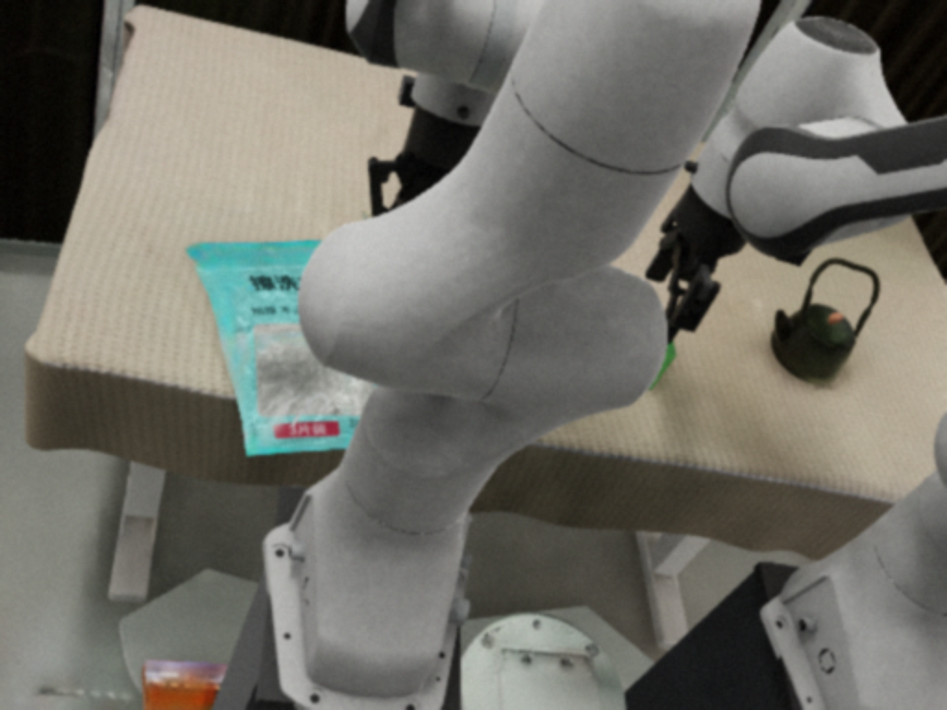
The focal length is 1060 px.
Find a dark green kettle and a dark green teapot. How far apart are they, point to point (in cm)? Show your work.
Dark green kettle: pixel (799, 357), depth: about 130.8 cm
Dark green teapot: pixel (836, 324), depth: about 130.9 cm
Difference in the image plane: about 6.1 cm
Depth difference = 130.9 - 130.8 = 0.1 cm
Total distance = sqrt(difference in the image plane^2 + depth difference^2) = sqrt(6.1^2 + 0.1^2) = 6.1 cm
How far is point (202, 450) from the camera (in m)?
1.101
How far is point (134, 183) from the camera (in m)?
1.167
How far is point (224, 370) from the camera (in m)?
1.047
